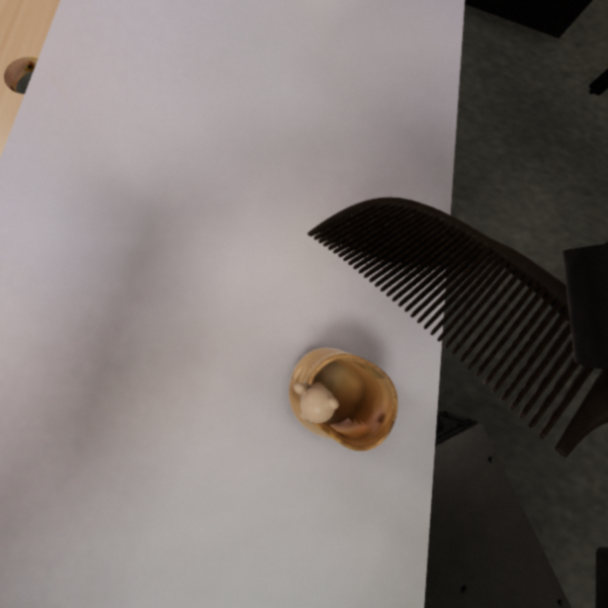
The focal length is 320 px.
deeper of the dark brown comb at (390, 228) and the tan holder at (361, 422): The tan holder.
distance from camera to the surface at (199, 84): 0.369 m.
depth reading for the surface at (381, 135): 0.379 m.
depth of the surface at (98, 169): 0.341 m.
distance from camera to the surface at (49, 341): 0.308 m.
